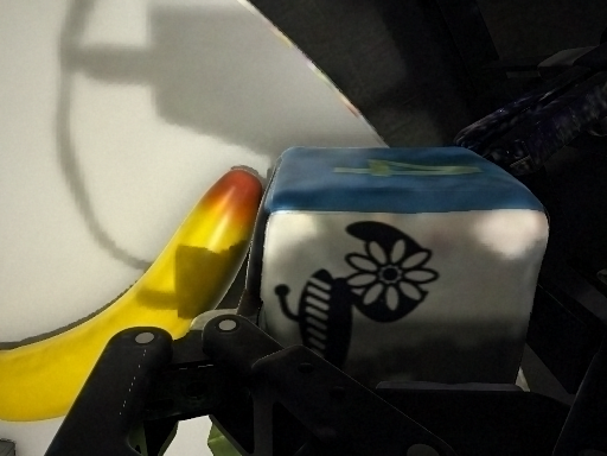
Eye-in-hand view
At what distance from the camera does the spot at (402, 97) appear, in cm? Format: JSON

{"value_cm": 89.1}

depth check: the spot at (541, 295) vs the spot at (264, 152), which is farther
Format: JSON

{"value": "spot at (264, 152)"}

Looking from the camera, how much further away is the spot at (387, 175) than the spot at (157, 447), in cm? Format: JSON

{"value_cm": 3.9}

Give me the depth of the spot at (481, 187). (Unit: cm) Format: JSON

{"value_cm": 11.9}

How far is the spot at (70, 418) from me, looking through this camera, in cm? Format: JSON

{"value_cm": 7.6}

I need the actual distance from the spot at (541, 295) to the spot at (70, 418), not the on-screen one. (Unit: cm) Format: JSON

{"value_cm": 13.0}

